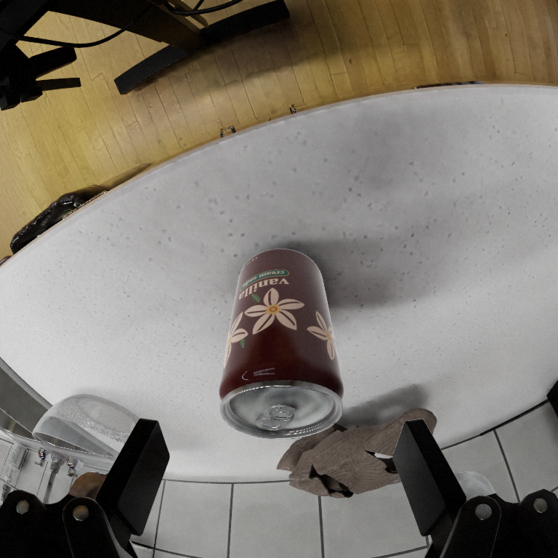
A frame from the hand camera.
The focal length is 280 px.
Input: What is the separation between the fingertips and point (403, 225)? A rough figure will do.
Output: 14 cm
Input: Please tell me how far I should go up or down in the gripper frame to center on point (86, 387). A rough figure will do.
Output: 15 cm down
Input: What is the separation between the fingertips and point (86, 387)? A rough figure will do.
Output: 35 cm
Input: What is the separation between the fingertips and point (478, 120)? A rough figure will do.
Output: 20 cm
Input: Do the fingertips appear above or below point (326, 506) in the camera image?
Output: above
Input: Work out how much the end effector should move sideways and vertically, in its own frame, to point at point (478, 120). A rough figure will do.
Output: 12 cm to the right, 14 cm up
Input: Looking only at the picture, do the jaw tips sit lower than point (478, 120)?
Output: yes
